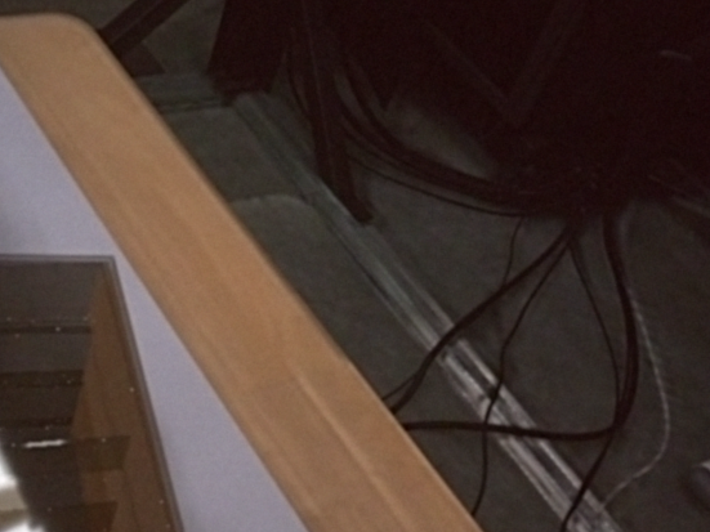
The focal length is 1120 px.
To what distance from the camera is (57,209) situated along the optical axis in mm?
626

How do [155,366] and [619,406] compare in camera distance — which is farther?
[619,406]

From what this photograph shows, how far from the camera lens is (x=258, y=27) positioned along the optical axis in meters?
1.726

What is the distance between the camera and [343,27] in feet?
6.002

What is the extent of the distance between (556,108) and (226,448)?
4.752 feet

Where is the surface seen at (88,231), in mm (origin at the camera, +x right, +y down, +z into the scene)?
(-150, -20, 622)

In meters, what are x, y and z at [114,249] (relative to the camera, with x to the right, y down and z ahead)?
(-0.135, -0.009, 0.618)

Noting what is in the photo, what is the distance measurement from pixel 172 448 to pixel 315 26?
3.845 ft

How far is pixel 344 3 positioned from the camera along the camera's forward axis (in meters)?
1.814

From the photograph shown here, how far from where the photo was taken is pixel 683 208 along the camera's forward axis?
1967 mm

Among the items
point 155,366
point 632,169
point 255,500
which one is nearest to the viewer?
point 255,500

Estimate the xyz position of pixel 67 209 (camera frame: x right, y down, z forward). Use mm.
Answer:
(-164, -32, 629)

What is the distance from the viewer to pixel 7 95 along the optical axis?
68.5cm

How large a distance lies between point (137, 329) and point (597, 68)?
4.730 ft

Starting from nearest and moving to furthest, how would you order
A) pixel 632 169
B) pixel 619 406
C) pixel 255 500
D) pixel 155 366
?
pixel 255 500
pixel 155 366
pixel 619 406
pixel 632 169

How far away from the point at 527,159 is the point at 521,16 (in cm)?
24.0

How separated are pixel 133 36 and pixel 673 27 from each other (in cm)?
92.2

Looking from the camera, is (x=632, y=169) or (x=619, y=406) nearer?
(x=619, y=406)

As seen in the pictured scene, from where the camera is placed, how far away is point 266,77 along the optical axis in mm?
1818

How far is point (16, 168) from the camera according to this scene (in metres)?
0.640

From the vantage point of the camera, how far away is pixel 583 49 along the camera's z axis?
1806 mm

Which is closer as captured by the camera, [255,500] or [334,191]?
[255,500]

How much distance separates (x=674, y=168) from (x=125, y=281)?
1619 mm
